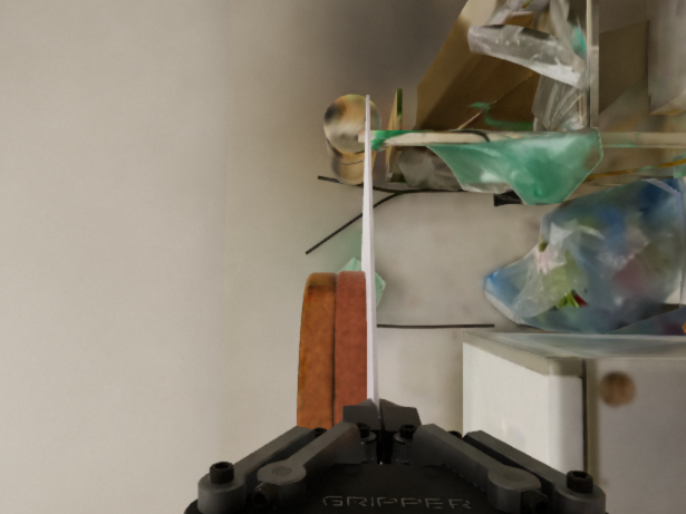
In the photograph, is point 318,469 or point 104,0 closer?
point 318,469

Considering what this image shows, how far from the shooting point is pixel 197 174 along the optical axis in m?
1.31

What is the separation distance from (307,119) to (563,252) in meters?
0.70

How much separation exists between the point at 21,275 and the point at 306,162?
0.78 m

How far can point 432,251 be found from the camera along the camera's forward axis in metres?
1.30

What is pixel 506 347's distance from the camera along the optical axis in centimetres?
88.3

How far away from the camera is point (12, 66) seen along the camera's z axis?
4.388ft

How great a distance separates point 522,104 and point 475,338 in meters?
0.57

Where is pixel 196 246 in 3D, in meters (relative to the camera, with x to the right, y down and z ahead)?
(-0.372, -0.025, 1.305)

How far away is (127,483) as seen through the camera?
127.4 cm

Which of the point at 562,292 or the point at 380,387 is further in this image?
the point at 380,387

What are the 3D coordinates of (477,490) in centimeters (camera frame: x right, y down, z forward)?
(3.2, 5.5, 12.2)

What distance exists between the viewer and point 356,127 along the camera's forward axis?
917 mm

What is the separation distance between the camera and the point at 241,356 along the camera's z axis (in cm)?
128.7

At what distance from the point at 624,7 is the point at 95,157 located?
140.8 centimetres

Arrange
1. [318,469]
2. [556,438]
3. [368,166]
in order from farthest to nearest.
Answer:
1. [556,438]
2. [368,166]
3. [318,469]

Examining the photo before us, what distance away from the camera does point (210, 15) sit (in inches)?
52.69
